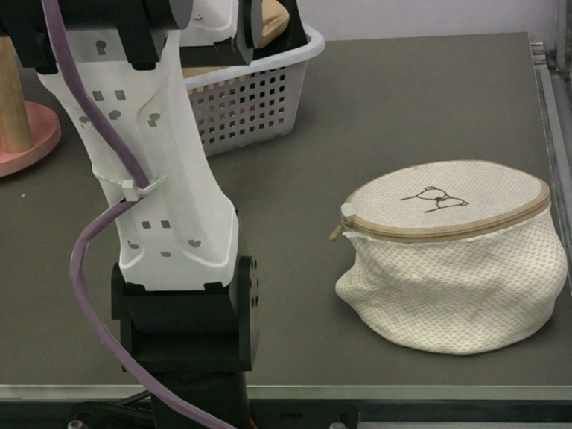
**Question:** What's the camera's distance to the cream bag at (410, 230)?
a) 17.9 centimetres
b) 175.6 centimetres
c) 38.3 centimetres
d) 82.0 centimetres
**Answer:** d

**Question:** I need the actual distance from the point at (533, 340) to the grey basket at (300, 57), not the on-screen one.
a) 107.5 centimetres
b) 41.2 centimetres
c) 173.5 centimetres
d) 66.6 centimetres
**Answer:** b

**Question:** The point at (259, 112) is further than the point at (464, 398) by how much?
a) 21.8 centimetres
b) 56.8 centimetres
c) 35.2 centimetres
**Answer:** c

**Question:** Okay, the point at (533, 340) versus the grey basket at (300, 57): which one's closer to the camera?
a) the point at (533, 340)
b) the grey basket at (300, 57)
**Answer:** a

**Question:** distance from the point at (259, 112) to the cream bag at (410, 230)?
a) 67.8 centimetres
b) 39.0 centimetres
**Answer:** b

